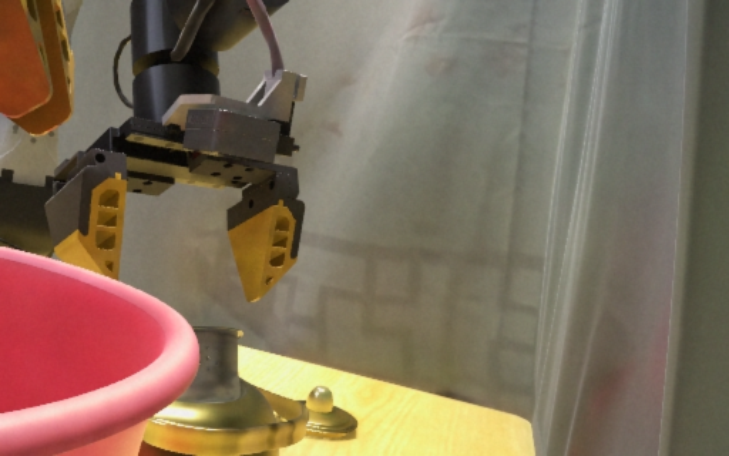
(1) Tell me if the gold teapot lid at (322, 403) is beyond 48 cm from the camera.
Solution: Yes.
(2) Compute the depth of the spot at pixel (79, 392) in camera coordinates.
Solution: Around 26.7 cm.
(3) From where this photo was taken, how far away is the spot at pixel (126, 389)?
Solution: Around 16.4 cm.
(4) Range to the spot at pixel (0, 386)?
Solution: Around 28.3 cm.
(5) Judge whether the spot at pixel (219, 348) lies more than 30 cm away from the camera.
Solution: Yes.
